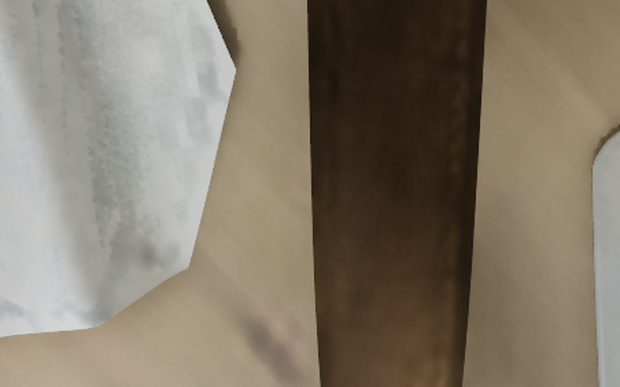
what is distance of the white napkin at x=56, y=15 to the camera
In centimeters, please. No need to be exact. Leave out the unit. 27
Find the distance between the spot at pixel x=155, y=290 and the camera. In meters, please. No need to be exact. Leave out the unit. 0.30
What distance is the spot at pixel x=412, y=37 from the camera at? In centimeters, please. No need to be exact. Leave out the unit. 15
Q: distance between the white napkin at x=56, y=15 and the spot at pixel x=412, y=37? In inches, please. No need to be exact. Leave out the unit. 6
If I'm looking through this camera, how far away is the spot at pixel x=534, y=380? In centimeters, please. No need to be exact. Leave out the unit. 30
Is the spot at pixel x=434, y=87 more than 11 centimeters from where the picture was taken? Yes.
